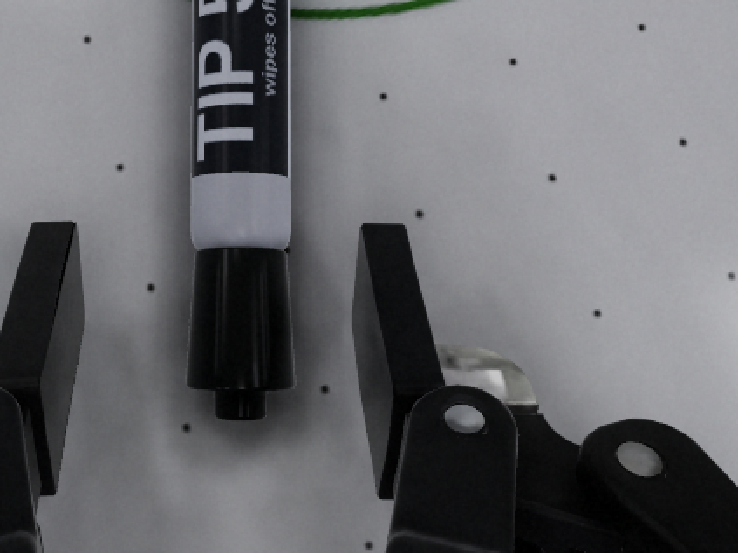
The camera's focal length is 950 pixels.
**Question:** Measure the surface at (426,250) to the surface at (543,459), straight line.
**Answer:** 64 millimetres

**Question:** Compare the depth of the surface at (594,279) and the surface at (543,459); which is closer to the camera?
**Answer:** The surface at (543,459)

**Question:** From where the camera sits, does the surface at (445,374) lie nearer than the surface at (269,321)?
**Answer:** Yes

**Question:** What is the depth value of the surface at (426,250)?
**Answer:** 177 millimetres

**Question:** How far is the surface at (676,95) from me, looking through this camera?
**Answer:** 184 millimetres

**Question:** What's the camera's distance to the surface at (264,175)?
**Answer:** 156 millimetres

